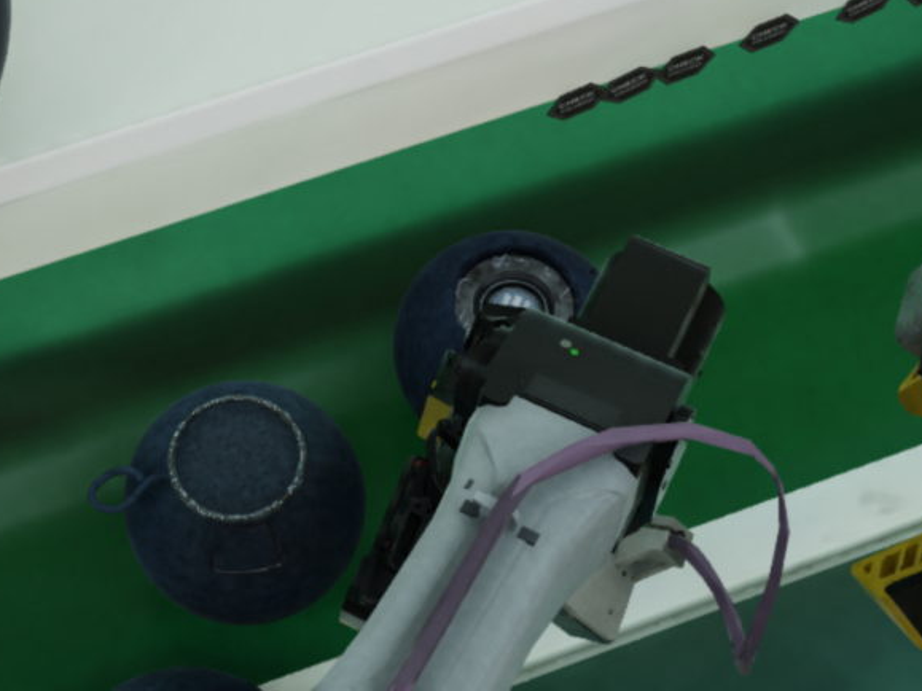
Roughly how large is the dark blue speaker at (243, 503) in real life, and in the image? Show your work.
Actual span ≈ 12.8 cm
Opposite edges: (158, 588), (331, 416)
Span in the image = √((331 - 158)² + (588 - 416)²) = 244 px
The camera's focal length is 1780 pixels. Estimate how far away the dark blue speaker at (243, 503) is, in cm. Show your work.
Distance = focal length · actual span / span in the image = 1780 · 12.8 / 244 = 93.4 cm
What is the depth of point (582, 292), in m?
0.955
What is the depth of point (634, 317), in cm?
73.1
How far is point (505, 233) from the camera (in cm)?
98.8
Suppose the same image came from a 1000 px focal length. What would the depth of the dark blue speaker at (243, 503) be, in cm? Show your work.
Distance = focal length · actual span / span in the image = 1000 · 12.8 / 244 = 52.5 cm
